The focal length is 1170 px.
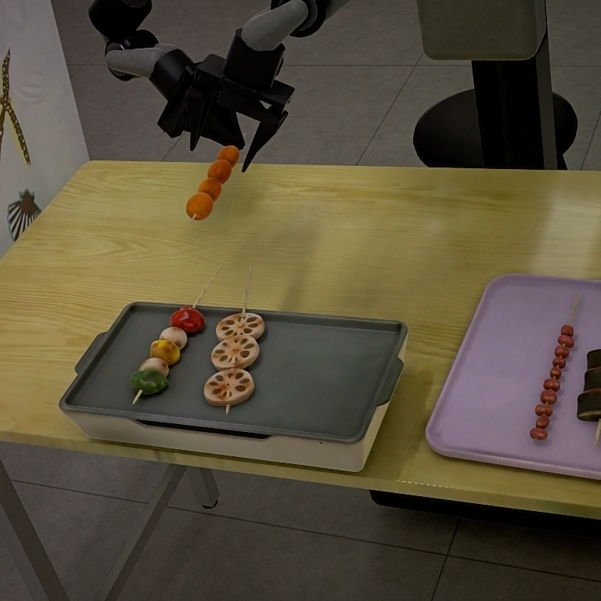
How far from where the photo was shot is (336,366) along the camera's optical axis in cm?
129.7

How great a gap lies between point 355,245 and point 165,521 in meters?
0.916

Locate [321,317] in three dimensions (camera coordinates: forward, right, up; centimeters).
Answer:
(135.5, 2.4, -1.9)

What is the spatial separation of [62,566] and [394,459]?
1.170 m

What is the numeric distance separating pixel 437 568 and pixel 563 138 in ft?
2.762

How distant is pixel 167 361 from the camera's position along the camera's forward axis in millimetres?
1344

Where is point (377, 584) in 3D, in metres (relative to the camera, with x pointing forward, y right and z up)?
(2.060, 0.135, -0.498)

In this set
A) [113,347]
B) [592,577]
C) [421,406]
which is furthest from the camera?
[592,577]

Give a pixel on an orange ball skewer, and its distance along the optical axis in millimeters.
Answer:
(217, 170), 1363 millimeters

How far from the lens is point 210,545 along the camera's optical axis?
220.6 cm

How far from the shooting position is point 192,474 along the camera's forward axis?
222.3 cm

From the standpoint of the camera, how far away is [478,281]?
1475mm

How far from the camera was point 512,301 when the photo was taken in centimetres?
142.2

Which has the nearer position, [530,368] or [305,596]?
[530,368]

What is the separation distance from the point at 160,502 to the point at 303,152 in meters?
1.457

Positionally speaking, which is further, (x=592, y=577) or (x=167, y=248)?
(x=592, y=577)

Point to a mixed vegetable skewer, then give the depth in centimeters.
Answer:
(183, 323), 138.0 centimeters

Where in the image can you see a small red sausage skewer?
(547, 394)

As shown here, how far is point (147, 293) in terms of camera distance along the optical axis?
1593 millimetres

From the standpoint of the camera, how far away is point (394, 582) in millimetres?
2055
